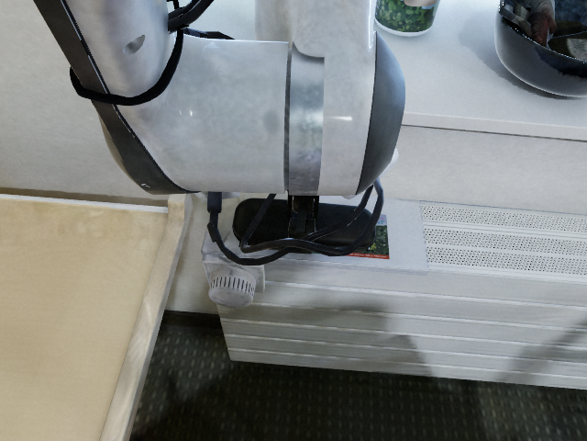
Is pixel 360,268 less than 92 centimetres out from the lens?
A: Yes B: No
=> A
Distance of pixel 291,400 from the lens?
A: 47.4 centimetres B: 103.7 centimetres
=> B
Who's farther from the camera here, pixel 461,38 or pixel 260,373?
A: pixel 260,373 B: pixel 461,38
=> A
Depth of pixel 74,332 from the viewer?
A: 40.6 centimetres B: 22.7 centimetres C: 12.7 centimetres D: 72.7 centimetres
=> A
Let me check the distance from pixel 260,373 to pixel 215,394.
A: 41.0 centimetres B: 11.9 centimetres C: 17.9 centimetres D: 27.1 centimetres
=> B
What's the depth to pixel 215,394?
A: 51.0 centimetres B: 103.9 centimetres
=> B
